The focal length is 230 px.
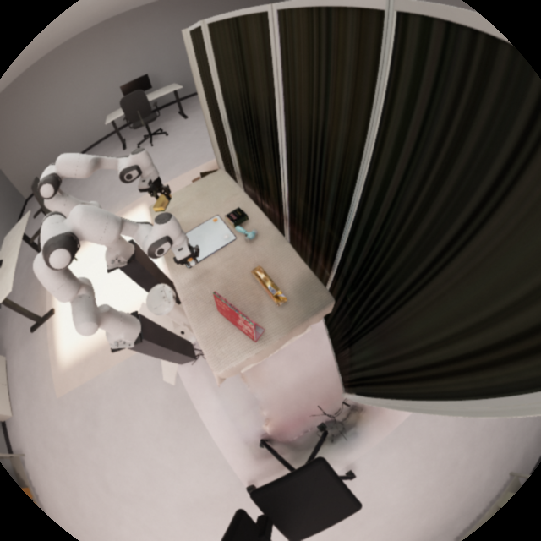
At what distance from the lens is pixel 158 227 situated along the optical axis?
75.5cm

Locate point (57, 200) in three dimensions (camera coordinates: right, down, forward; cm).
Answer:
(-95.2, -31.2, 67.2)

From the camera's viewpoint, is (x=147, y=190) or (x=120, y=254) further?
(x=120, y=254)

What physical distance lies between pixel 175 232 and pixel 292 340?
3.682 feet

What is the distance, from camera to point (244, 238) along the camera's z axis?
1134 millimetres

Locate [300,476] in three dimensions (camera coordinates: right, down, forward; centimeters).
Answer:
(14.4, 98.8, 77.5)

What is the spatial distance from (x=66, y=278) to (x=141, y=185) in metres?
0.583

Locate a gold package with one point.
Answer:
(281,297)

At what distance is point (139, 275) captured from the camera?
1.314 m

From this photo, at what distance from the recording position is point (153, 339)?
1.043 metres

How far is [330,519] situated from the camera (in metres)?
0.619

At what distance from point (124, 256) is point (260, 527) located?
1600 millimetres

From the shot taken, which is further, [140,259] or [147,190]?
[140,259]

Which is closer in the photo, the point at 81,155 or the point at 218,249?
the point at 81,155

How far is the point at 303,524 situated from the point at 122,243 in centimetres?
180.6

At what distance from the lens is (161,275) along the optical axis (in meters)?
1.534

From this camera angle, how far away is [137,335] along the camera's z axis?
0.935m

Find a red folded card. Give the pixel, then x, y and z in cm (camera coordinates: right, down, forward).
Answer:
[245, 322], at (-9.0, 18.8, 80.8)

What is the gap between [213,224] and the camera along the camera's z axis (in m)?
1.231
